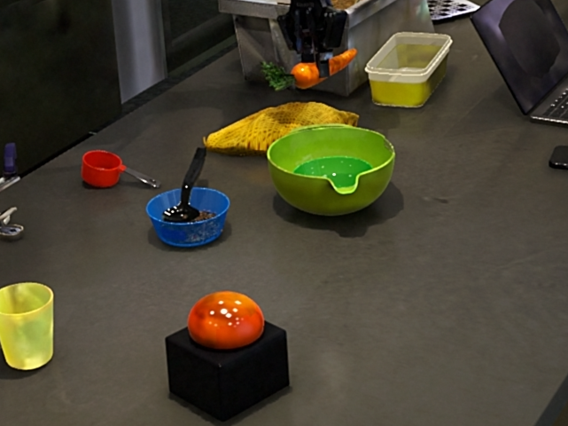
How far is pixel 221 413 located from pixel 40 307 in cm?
29.4

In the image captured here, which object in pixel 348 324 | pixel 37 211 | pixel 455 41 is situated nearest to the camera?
pixel 348 324

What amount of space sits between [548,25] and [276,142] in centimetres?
68.0

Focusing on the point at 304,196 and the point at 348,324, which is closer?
the point at 348,324

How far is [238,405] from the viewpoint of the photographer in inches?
57.59

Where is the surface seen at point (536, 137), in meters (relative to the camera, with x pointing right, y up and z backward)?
(0.408, 0.123, -2.135)

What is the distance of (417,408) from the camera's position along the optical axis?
4.809 feet

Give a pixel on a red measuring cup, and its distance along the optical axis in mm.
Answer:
(97, 161), 2070 mm

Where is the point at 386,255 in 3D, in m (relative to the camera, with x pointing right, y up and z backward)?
(0.140, -0.057, -1.794)

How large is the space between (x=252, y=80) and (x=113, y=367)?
0.969 meters

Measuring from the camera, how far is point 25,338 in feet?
5.062

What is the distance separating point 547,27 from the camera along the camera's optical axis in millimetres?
2351

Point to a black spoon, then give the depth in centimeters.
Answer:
[196, 162], 197.3 centimeters

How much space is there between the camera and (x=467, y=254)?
1.785 m

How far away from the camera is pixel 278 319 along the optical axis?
1.653 m

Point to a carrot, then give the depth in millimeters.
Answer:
(307, 79), 1962 millimeters

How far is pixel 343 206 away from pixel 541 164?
0.369 metres

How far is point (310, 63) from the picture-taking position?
1.979 meters

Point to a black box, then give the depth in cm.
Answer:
(235, 374), 144.3 cm

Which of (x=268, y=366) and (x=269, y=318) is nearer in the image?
(x=268, y=366)

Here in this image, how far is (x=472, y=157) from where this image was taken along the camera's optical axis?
2.074 metres
